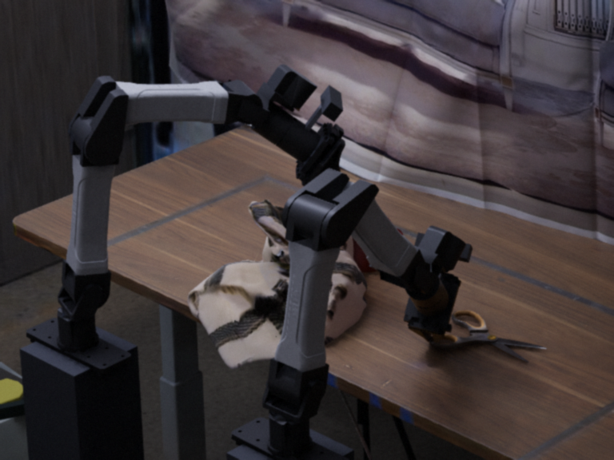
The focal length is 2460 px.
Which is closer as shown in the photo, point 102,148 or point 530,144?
point 102,148

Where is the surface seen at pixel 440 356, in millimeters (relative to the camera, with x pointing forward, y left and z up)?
(4072, -222, -210)

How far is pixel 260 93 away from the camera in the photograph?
4.09 meters

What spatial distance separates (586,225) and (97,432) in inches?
38.53

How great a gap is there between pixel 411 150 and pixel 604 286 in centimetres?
51.9

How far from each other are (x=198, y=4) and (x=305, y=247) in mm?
1381

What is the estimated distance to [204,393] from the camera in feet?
18.80

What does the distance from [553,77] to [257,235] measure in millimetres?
619

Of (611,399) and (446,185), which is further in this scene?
(446,185)

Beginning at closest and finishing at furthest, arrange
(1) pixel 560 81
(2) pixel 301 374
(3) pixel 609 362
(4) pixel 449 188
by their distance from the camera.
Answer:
1. (2) pixel 301 374
2. (3) pixel 609 362
3. (1) pixel 560 81
4. (4) pixel 449 188

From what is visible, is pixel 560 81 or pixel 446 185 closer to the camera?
pixel 560 81

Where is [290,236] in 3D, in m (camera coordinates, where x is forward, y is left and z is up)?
(3.697, 0.025, -0.010)

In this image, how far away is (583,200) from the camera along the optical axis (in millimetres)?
4422

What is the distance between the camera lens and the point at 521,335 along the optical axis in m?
4.13

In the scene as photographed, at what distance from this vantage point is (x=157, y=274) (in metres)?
4.37

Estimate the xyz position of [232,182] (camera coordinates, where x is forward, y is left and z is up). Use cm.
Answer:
(470.9, 14.3, 9.1)

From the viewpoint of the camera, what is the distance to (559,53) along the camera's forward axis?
4.29m

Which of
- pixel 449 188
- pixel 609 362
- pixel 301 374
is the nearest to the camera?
pixel 301 374

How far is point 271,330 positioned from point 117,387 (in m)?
0.28

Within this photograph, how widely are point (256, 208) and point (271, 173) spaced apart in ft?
1.80

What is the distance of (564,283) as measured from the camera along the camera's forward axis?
169.25 inches

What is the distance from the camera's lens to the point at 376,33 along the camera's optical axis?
468.2 cm

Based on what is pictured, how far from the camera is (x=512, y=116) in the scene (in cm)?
443.2
